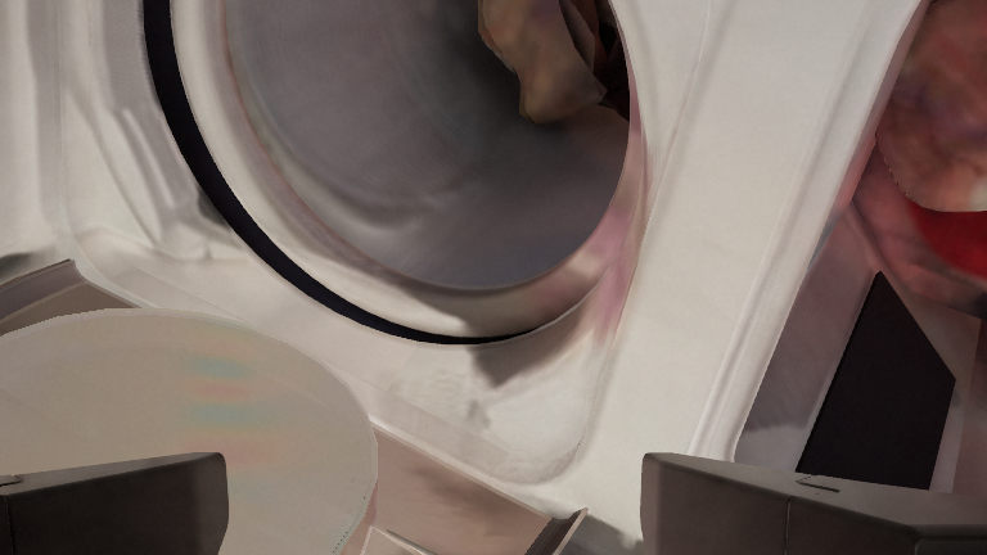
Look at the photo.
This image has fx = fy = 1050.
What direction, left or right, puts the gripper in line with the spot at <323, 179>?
left
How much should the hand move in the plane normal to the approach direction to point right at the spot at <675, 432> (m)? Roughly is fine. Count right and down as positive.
[0.07, 0.07]
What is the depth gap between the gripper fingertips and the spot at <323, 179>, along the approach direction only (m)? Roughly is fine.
0.36
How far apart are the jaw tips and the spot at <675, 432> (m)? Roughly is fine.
0.21
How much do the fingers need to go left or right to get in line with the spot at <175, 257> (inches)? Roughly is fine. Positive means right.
-5
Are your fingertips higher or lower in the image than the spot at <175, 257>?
lower
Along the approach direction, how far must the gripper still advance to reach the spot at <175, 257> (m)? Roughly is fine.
0.29
